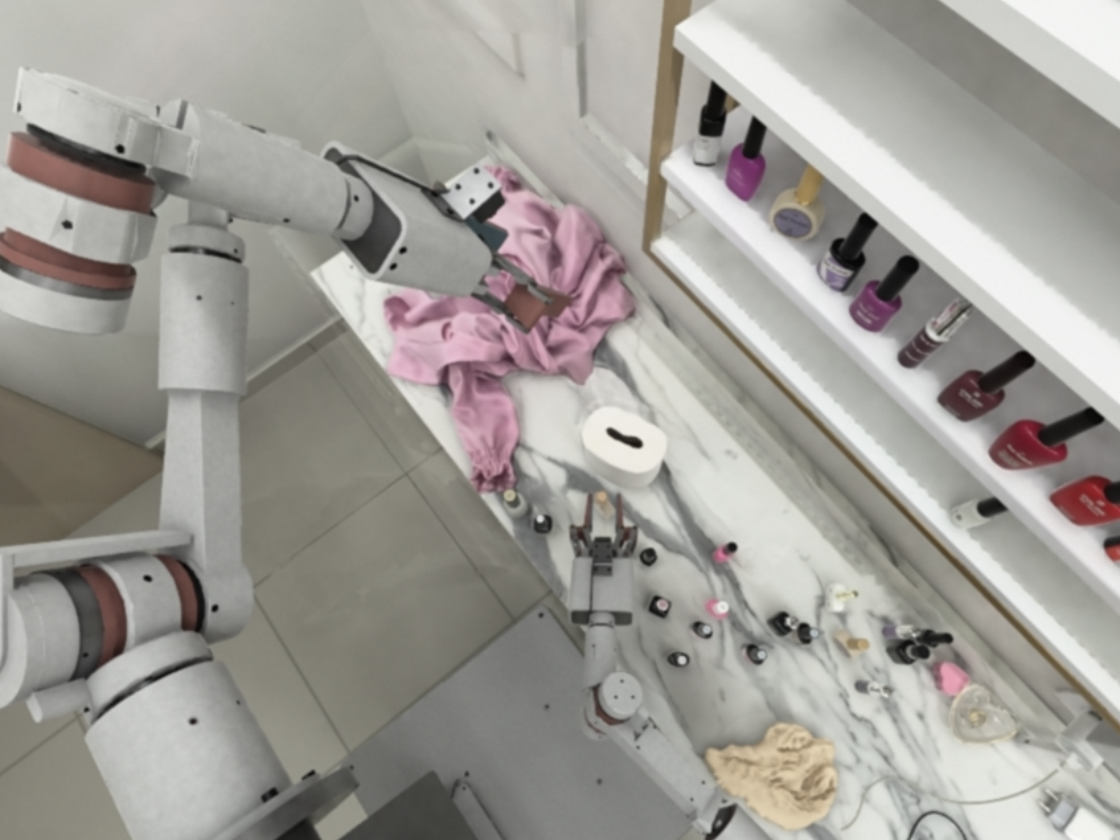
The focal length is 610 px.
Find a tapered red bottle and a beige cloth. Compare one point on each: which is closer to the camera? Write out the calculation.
Tapered red bottle: at (1026, 447), depth ≈ 43.5 cm
Beige cloth: at (780, 770), depth ≈ 85.1 cm
Comparison: 43.5 < 85.1
Closer: tapered red bottle
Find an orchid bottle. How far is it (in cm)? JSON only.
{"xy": [751, 171], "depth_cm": 52.1}
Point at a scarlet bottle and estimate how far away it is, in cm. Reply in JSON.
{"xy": [1096, 508], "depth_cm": 43.0}
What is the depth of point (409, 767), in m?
1.332
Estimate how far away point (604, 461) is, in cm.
92.4
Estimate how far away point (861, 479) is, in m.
0.872
